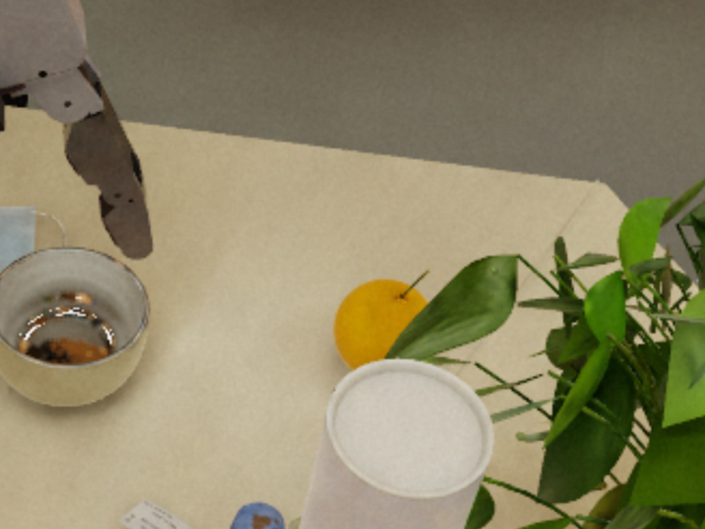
hey which is further back, the silver metal bowl seen at (72, 325) or point (237, 525)
(A) point (237, 525)
(B) the silver metal bowl seen at (72, 325)
Answer: B
ok so point (46, 330) and point (87, 95), which one is further away from the camera in this shot
(A) point (87, 95)
(B) point (46, 330)
Answer: B
From the camera's point of view, how much farther is point (119, 216) than point (456, 321)?
(A) 23 centimeters
(B) 13 centimeters
Answer: B
